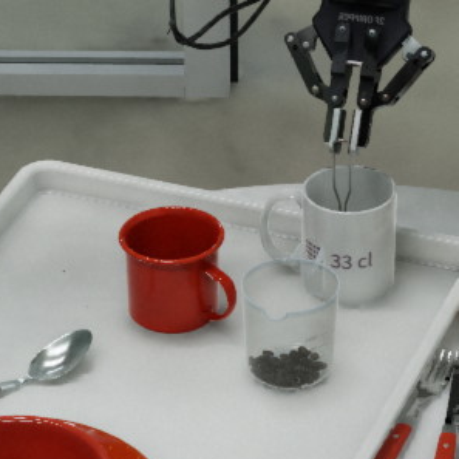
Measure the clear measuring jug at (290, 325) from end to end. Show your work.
Physical size: about 11.2 cm
Edges: (290, 258), (290, 389)
Size in the image = 389 - 258 = 131 px
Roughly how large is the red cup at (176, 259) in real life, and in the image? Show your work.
Physical size: about 11.4 cm
Edges: (169, 205), (186, 332)
Size in the image = sqrt((186 - 169)^2 + (332 - 205)^2) = 128 px
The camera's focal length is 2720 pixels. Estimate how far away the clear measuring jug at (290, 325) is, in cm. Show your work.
Depth = focal length * physical size / size in the image = 2720 * 11.2 / 131 = 232.5 cm
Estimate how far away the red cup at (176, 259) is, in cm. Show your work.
Depth = focal length * physical size / size in the image = 2720 * 11.4 / 128 = 242.2 cm
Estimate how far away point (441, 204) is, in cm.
251.4
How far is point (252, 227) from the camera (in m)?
2.488
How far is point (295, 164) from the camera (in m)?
3.984
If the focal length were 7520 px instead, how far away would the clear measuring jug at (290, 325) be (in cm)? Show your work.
Depth = focal length * physical size / size in the image = 7520 * 11.2 / 131 = 642.9 cm
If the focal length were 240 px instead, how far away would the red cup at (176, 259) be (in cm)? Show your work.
Depth = focal length * physical size / size in the image = 240 * 11.4 / 128 = 21.4 cm
